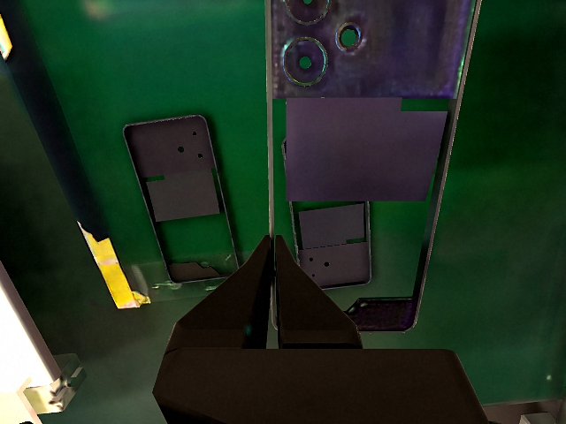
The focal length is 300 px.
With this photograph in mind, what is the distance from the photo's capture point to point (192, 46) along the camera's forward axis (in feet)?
0.826

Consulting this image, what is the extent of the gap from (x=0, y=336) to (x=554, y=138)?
1.630 ft

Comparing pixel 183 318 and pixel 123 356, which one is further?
pixel 123 356

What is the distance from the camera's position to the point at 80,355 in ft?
1.220

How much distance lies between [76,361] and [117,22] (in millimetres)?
298

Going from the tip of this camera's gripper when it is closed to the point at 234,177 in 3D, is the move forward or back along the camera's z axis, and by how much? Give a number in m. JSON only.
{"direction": "forward", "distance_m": 0.142}

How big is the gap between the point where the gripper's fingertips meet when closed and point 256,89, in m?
0.168

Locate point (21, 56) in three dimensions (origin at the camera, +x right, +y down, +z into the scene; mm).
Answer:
(-218, -129, 253)

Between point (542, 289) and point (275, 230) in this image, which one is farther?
point (542, 289)

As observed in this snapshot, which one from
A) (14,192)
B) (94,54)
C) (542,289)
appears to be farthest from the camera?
(542,289)

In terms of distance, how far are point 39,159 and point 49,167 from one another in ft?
0.036

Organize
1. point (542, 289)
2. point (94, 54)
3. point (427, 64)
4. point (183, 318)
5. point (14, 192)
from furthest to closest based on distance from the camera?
1. point (542, 289)
2. point (14, 192)
3. point (94, 54)
4. point (427, 64)
5. point (183, 318)

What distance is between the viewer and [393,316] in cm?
15.9

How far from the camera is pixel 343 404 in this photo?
0.064 m

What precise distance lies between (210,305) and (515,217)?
34.4 cm

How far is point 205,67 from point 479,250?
32.8 cm

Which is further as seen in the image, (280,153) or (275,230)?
(275,230)

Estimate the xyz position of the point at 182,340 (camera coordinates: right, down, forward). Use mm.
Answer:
(-24, 31, 73)

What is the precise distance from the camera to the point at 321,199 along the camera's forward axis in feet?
0.460

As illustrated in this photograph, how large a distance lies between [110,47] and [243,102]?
116mm

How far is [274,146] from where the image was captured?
28.2 cm

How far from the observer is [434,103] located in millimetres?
270

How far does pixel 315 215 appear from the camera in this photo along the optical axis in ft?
0.993

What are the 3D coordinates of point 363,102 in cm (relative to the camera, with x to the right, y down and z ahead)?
(3.2, -4.4, 12.0)

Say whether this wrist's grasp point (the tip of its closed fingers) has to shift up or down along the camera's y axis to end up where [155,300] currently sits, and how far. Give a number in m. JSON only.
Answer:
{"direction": "down", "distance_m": 0.085}

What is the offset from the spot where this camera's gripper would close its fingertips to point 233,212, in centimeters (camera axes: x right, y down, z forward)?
(-4.5, -1.6, 15.5)

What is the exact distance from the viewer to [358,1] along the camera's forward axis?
0.108 m
